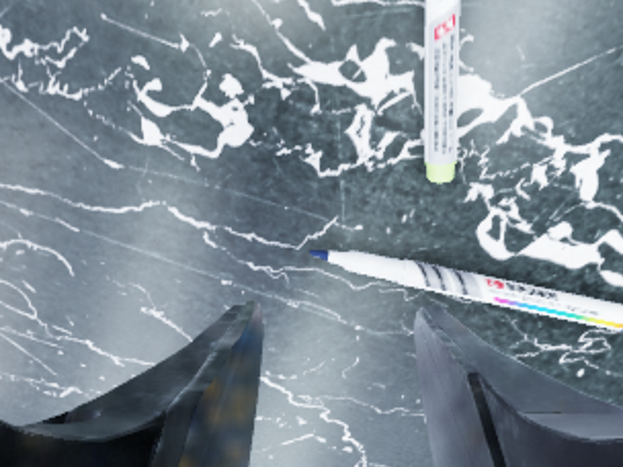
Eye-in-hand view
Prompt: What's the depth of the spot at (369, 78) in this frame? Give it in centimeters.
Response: About 19.9 centimeters.

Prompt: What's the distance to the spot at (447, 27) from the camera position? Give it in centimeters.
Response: About 18.1 centimeters.

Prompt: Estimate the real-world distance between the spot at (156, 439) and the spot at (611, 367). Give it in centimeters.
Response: About 23.8 centimeters.

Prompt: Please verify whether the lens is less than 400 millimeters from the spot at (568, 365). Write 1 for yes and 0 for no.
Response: 1

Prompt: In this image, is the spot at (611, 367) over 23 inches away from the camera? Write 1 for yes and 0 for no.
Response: 0

